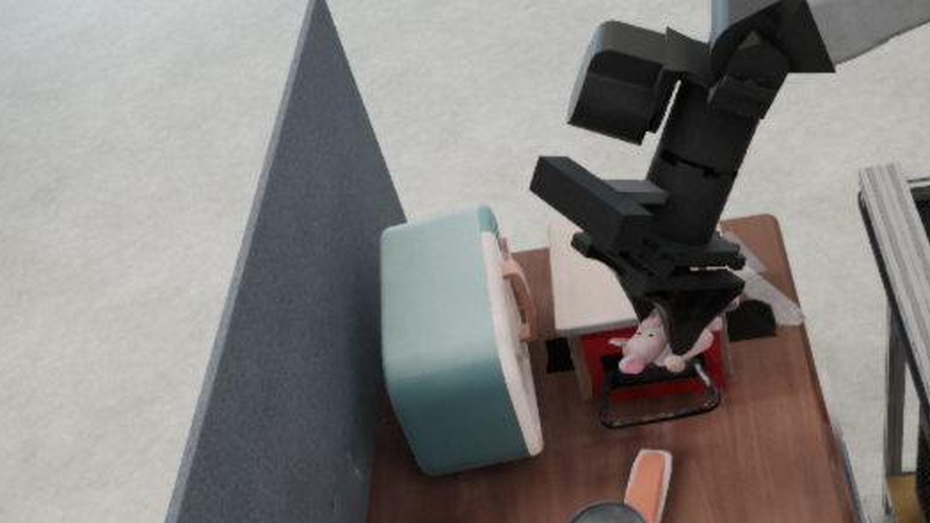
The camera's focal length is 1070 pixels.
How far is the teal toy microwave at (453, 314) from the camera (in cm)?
96.0
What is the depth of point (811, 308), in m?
1.823
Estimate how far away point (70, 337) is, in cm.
235.5
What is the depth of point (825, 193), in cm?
201.3
